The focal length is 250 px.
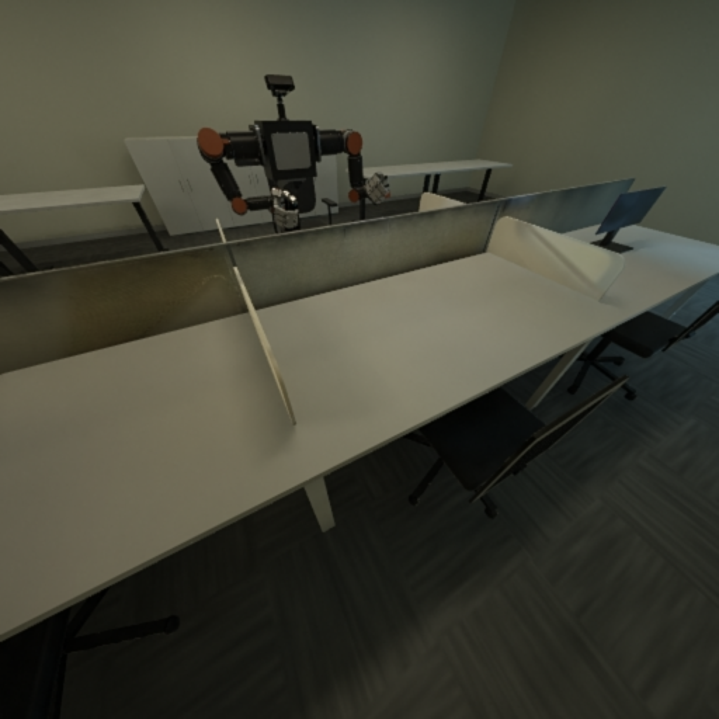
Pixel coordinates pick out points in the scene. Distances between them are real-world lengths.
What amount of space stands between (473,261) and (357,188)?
109.7 cm

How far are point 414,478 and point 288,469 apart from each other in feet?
2.968

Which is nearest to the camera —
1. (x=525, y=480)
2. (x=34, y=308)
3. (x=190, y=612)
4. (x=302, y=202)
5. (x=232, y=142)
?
(x=34, y=308)

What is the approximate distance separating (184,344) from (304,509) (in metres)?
0.887

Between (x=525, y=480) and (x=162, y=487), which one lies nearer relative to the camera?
(x=162, y=487)

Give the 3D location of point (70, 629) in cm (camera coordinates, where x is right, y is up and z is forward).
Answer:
(-95.3, -89.3, 83.1)

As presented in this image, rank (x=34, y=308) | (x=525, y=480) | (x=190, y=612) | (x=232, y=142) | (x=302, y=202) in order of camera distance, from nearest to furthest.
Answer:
(x=34, y=308), (x=190, y=612), (x=525, y=480), (x=232, y=142), (x=302, y=202)

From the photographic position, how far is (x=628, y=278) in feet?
4.191

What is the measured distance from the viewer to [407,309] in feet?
3.495

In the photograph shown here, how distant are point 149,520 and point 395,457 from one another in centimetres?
107.6

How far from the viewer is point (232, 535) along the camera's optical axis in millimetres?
1108

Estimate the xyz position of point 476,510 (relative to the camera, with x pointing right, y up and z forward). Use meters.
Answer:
(0.552, -0.710, 1.183)

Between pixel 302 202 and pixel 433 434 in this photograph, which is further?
pixel 302 202

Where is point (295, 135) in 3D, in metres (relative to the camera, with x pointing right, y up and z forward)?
(-0.388, 1.360, 1.526)

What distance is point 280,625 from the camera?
914 mm

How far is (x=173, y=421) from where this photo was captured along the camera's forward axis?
0.673m

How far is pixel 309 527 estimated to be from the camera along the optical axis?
44.56 inches

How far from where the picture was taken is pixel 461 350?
2.897ft

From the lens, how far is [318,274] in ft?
3.695

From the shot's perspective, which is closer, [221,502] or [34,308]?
[221,502]

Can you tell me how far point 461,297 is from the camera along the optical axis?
3.744 ft

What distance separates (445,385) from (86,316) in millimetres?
1190

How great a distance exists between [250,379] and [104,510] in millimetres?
408
